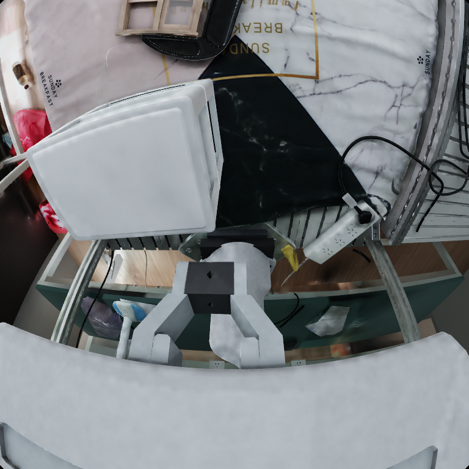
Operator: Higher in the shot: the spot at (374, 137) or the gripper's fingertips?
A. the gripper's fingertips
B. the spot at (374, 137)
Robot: B
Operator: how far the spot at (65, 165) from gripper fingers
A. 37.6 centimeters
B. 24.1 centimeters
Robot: B
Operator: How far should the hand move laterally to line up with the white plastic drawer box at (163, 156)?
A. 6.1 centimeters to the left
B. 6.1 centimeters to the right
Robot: A
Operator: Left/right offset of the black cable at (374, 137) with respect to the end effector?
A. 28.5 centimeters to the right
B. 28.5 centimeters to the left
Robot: A
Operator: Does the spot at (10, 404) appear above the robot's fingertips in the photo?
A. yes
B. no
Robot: B
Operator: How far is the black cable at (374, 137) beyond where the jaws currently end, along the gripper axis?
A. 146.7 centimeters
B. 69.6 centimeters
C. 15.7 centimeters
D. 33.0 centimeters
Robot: D
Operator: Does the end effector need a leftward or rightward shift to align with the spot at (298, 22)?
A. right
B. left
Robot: A
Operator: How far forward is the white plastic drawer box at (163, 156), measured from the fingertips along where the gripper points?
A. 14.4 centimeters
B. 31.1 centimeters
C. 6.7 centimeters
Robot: A
